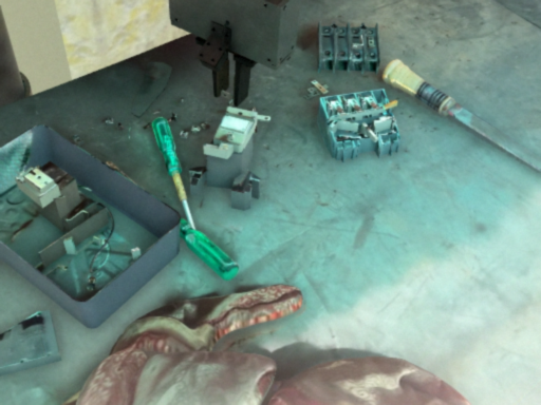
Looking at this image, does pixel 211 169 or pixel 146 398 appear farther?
pixel 211 169

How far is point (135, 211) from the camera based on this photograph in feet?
2.48

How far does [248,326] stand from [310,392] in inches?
5.19

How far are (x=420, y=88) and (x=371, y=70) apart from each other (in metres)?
0.09

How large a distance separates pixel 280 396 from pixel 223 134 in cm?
31.4

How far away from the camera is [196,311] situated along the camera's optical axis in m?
0.67

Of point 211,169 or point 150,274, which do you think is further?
point 211,169

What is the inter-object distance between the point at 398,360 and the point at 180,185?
1.057 ft

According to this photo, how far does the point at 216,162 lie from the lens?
77.4 cm

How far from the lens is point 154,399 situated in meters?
0.55

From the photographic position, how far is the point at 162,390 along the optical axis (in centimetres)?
55.3

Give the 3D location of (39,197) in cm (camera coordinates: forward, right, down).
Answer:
(68.6, -23.1, -0.5)

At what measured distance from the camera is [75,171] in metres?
0.79

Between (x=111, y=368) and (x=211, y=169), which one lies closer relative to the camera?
(x=111, y=368)

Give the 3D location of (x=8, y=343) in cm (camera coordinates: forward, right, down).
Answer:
(64.4, -24.6, 13.3)

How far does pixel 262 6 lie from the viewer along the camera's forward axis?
0.72 meters

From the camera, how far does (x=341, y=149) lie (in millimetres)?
829
